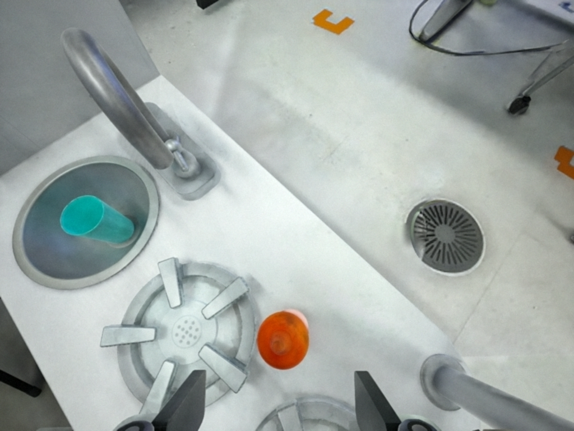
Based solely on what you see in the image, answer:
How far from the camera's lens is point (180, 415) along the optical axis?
87 millimetres

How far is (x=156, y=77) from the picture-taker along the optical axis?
1.168 feet

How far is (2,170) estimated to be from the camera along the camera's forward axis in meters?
0.30

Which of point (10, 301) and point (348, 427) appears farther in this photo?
point (10, 301)

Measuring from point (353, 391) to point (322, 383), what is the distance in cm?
2.9

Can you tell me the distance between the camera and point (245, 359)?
22.2 cm

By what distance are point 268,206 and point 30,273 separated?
265mm

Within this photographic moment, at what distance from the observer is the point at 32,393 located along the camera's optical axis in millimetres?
586

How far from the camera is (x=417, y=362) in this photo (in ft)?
0.75

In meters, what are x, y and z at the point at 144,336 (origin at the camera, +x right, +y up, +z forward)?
(-0.128, -0.109, 0.217)

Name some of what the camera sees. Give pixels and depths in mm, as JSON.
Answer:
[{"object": "tap spout", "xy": [99, 85], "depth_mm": 145}, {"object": "faucet handle", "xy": [186, 159], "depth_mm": 256}, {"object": "turquoise cup", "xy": [104, 219], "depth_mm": 278}]

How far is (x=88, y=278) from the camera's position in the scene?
255 mm

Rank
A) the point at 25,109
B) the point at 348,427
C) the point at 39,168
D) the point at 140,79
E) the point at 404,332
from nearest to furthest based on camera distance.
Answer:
the point at 348,427, the point at 404,332, the point at 25,109, the point at 39,168, the point at 140,79

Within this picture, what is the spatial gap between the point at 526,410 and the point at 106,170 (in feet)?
1.48

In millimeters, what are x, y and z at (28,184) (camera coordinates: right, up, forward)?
(-321, 39, 298)

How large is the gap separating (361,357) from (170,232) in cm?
24.0

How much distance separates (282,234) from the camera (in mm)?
273

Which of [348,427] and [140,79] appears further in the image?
[140,79]
